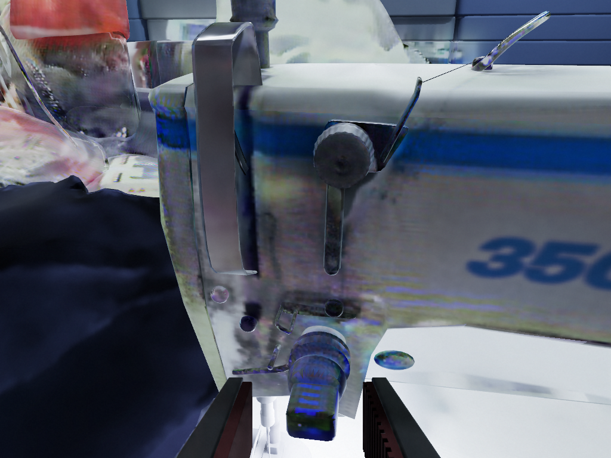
Is the gripper more to the left than the oval disc is?
Yes
Hey, is point <14, 231> within 20 centimeters of your fingertips right now?
No
Which side of the fingers is point <157, 324> on, and how far over? No need to be exact. Reply in plain English.
Measured left/right from the fingertips, point <157, 324> sits 11 centimeters to the left.
How far does the hand have to reach forward to get level with the oval disc? No need to be exact. Reply in plain English.
The gripper's remaining advance to be level with the oval disc is 5 centimeters.
What move do the gripper fingers need, in their own frame, to reach the dark stepped cylinder? No need to be exact. Reply in plain English.
The TCP reaches the dark stepped cylinder after a tool-frame translation of 0 centimeters to the right, 0 centimeters up and 1 centimeter forward.
How distant is point <127, 300> from the gripper fingertips? No need to be exact. Reply in plain English.
Straight-line range from the fingertips to point <127, 300>: 26 centimeters.
Depth reading at point <157, 324>? No need to be exact. Reply in plain English.
Relative to the camera, point <157, 324> sits at a depth of 34 centimeters.
